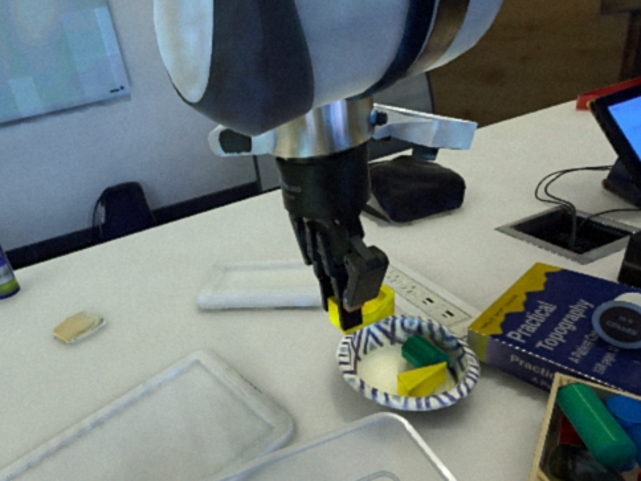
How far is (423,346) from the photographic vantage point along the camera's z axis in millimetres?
536

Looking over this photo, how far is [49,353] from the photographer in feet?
1.996

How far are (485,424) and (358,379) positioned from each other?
0.427ft

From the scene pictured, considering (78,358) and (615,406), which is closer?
(615,406)

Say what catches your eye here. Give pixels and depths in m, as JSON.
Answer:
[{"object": "white rectangular tray", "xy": [284, 285], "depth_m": 0.704}]

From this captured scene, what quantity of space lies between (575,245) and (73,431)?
2.797 feet

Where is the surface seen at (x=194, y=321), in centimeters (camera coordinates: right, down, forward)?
(-21.6, 12.8, 66.3)

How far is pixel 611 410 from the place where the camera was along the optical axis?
1.376ft

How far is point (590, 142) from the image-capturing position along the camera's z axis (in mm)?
1239

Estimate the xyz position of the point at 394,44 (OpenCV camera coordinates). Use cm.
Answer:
(2.7, -8.9, 20.6)

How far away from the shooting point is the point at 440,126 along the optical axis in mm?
335

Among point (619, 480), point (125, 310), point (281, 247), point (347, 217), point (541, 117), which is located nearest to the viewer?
point (347, 217)

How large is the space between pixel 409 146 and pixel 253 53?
1630mm

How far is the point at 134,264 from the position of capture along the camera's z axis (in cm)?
85.1

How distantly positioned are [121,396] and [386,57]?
504 millimetres

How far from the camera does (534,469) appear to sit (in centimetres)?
37.1

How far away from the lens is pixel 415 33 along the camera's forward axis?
0.205 meters

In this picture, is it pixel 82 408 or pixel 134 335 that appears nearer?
pixel 82 408
